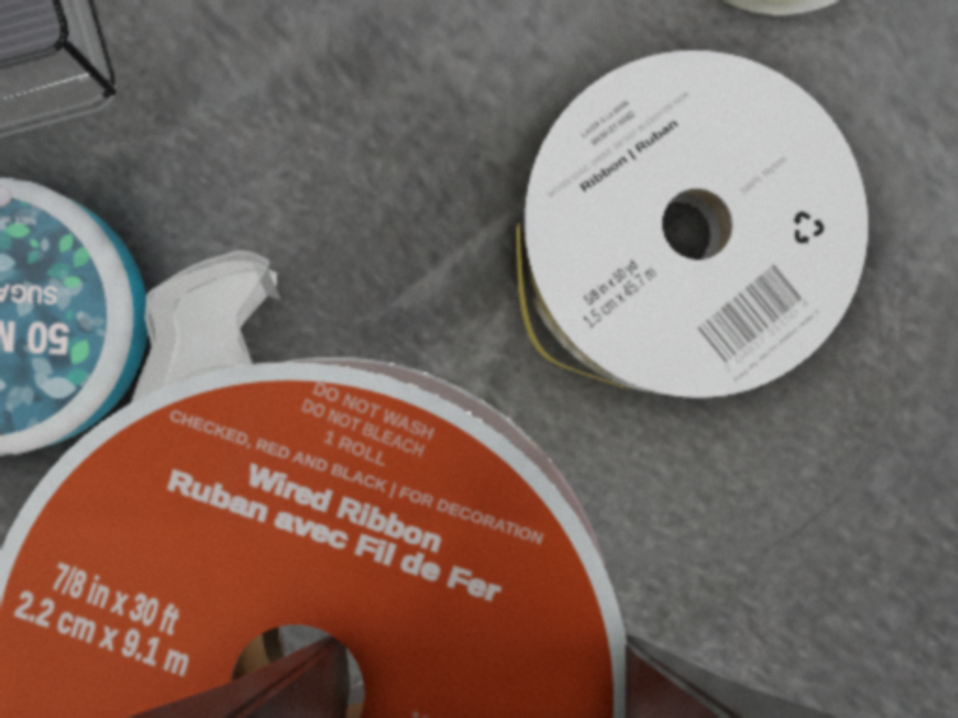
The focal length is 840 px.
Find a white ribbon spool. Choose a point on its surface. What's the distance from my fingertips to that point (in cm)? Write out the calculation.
Where the fingertips would meet: pixel (476, 658), depth: about 13.2 cm
White ribbon spool: pixel (715, 156), depth: about 24.1 cm
Ahead = object depth - fingertip depth = 24.1 - 13.2 = 10.9 cm
Right of the fingertips: about 6.8 cm
Down from the fingertips: about -10.5 cm
Distance = sqrt(ahead^2 + right^2 + down^2) = sqrt(10.9^2 + 6.8^2 + (-10.5)^2) = 16.6 cm
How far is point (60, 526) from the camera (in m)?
0.126
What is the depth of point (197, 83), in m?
0.250
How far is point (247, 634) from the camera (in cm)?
12.5
